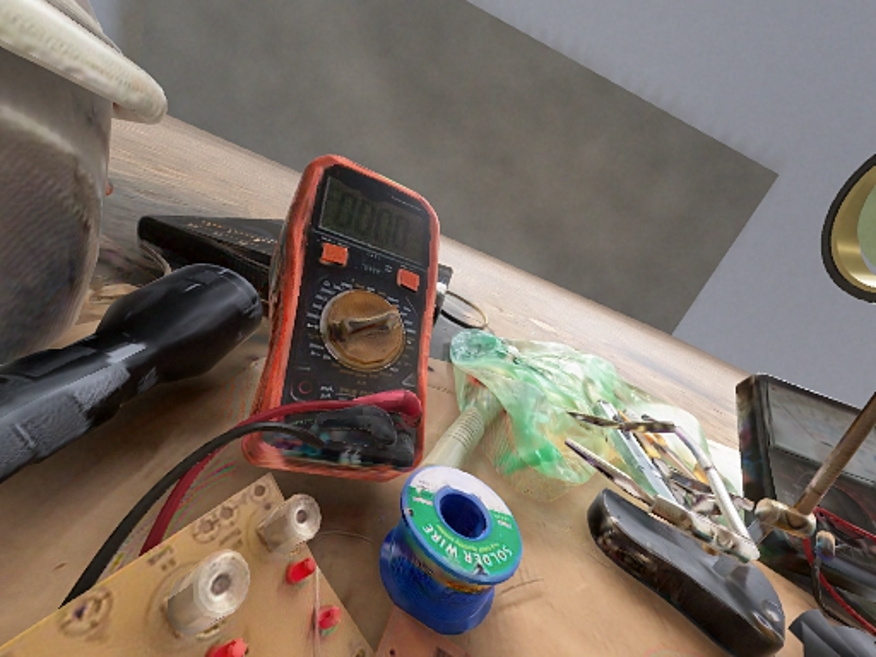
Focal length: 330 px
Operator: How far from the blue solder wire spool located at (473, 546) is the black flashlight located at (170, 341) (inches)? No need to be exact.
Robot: approx. 7 in
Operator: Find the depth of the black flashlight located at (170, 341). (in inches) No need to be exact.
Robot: approx. 7 in
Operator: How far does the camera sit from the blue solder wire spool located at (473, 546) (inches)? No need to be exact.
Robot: approx. 5 in
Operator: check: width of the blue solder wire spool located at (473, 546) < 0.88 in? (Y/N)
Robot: N
